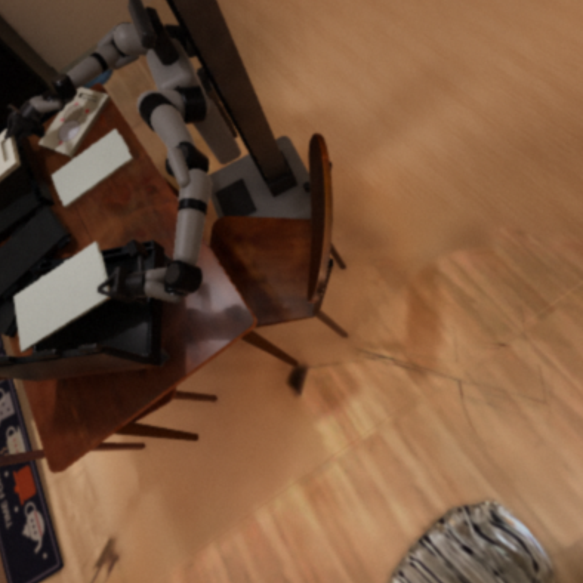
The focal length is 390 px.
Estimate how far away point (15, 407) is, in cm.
199.8
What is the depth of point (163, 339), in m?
1.063
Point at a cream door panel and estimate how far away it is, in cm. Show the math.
Position in the image: (59, 141)
Opposite edges: (54, 150), (95, 90)
Apparent size = sqrt((95 - 54)**2 + (150 - 90)**2) = 73 px
True size ~ 27.6 cm
Depth = focal length * true size / apparent size = 390 * 27.6 / 73 = 147.5 cm
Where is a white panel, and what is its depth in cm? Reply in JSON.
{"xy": [54, 293], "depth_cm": 98.0}
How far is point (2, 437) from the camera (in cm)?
196.2
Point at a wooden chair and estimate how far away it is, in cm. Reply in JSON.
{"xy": [267, 250], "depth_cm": 140.1}
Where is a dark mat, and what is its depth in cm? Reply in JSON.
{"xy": [34, 542], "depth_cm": 174.1}
